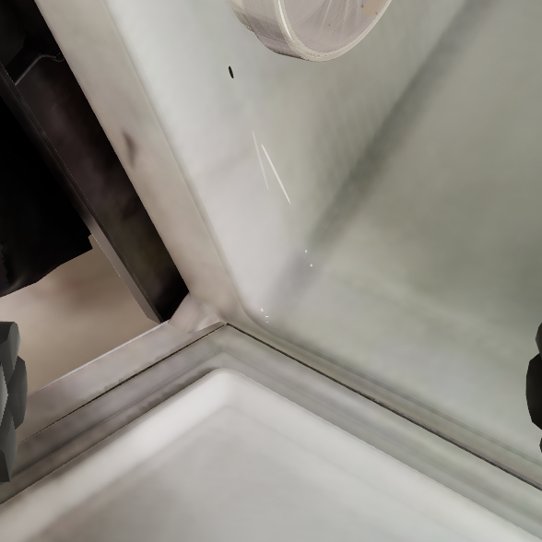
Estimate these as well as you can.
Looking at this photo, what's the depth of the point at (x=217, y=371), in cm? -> around 36.2 centimeters
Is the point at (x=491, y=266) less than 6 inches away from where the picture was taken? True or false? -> false
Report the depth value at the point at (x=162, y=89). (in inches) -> around 10.6 inches
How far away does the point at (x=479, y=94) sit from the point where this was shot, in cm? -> around 42.0 centimeters
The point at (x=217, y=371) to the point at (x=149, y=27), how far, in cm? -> around 14.8 centimeters
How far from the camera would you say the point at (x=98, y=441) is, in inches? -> around 12.6 inches
